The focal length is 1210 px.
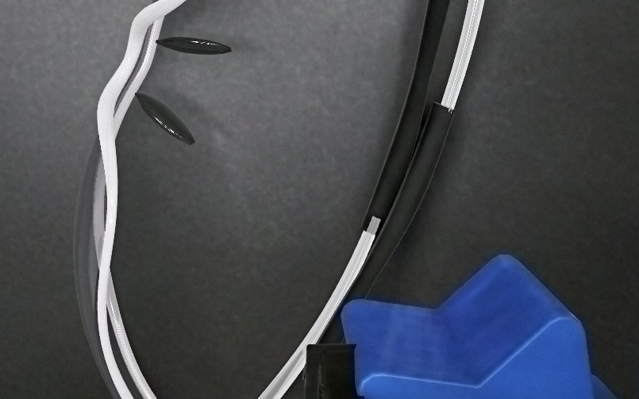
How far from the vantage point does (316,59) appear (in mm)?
249

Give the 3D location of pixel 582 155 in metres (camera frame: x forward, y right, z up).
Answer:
(0.252, 0.055, 0.009)

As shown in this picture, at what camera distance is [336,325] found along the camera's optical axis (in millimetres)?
231

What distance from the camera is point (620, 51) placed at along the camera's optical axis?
24.9cm

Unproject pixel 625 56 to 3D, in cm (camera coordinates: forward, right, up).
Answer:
(24.9, 6.3, 2.9)

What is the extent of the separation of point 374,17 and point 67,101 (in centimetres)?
6.6

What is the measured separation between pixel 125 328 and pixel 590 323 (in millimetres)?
99

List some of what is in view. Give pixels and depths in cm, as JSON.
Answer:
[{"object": "clear safety glasses", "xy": [119, 381], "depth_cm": 22.3}]

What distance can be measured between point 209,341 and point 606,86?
0.325ft

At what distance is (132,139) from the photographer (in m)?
0.252

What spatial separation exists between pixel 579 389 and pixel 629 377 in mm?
117

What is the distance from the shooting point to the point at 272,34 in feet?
0.816

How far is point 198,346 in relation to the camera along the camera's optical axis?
25.9cm

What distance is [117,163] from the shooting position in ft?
0.829

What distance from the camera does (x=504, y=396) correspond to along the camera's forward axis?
148 mm
